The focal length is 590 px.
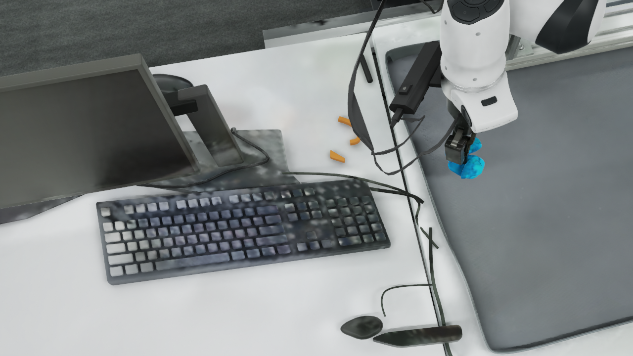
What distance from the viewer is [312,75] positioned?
1206 mm

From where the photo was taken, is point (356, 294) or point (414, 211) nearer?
point (356, 294)

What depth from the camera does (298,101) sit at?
1.181 metres

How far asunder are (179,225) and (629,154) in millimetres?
831

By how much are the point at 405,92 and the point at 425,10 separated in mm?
526

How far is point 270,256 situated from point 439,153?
372mm

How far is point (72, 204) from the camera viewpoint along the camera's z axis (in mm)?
1113

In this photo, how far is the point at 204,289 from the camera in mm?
1025

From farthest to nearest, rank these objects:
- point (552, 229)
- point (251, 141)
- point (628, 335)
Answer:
1. point (251, 141)
2. point (552, 229)
3. point (628, 335)

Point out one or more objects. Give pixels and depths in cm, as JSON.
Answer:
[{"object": "monitor cable", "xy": [234, 128], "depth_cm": 106.8}, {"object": "black keyboard", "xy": [227, 239], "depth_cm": 103.4}]

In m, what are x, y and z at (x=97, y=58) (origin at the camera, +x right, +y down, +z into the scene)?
(-0.839, -0.459, 2.252)

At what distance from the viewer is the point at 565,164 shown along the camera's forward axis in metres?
1.081

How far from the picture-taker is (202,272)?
1033 millimetres

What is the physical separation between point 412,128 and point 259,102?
12.22 inches

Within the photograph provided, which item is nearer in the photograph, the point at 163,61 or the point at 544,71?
the point at 544,71

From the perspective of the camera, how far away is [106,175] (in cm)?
101.4

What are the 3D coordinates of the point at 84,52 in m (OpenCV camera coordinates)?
(-0.894, -0.483, 2.268)

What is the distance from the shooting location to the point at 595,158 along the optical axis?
108.2 centimetres
